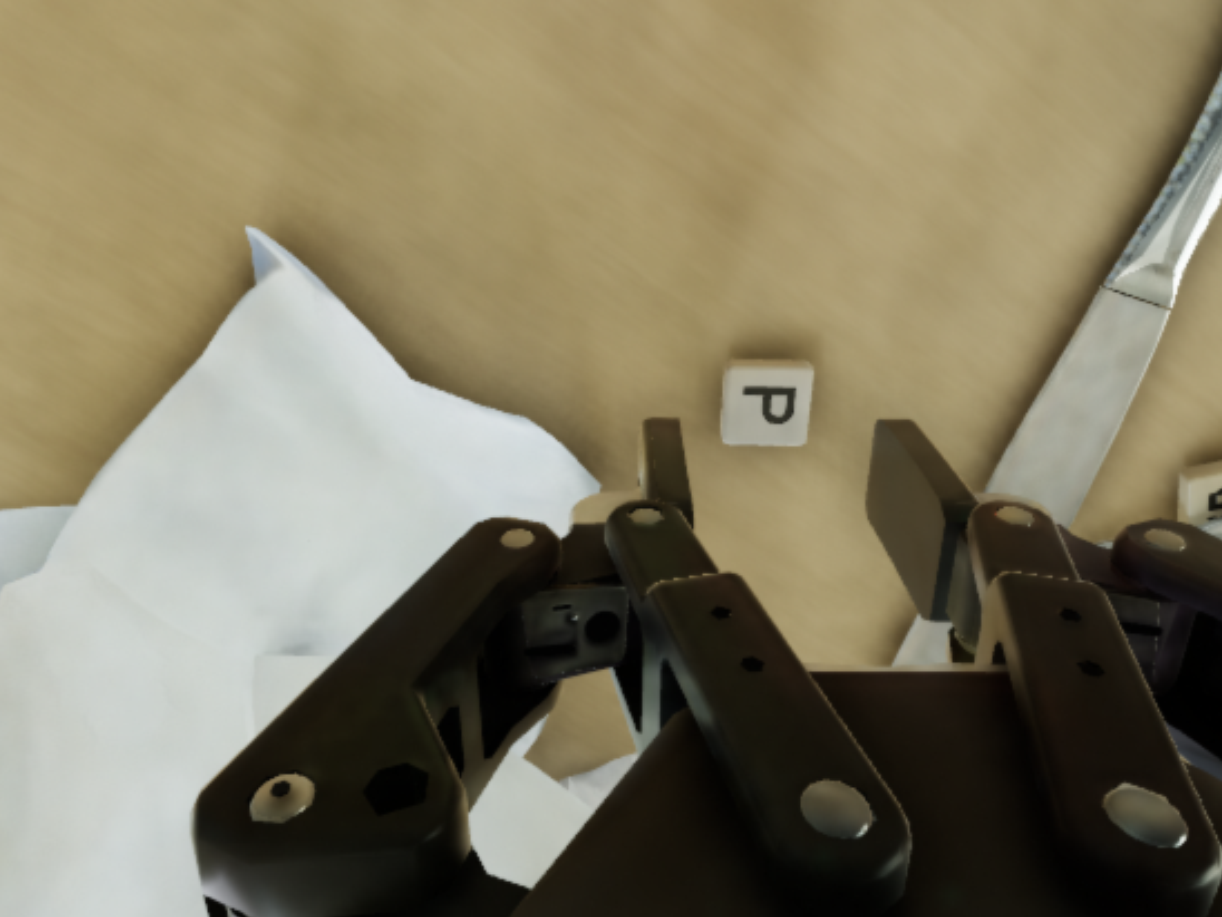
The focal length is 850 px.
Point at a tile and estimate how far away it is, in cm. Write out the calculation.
Position in the image: (761, 391)
Endpoints: (723, 399), (809, 403)
Size in the image = √((809 - 723)² + (403 - 399)²) = 86 px
Physical size ≈ 1.9 cm
Distance from the camera = focal length × physical size / size in the image = 850 × 1.9 / 86 = 18.8 cm
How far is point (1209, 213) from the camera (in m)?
0.17
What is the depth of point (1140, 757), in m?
0.07
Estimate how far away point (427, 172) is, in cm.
17.1
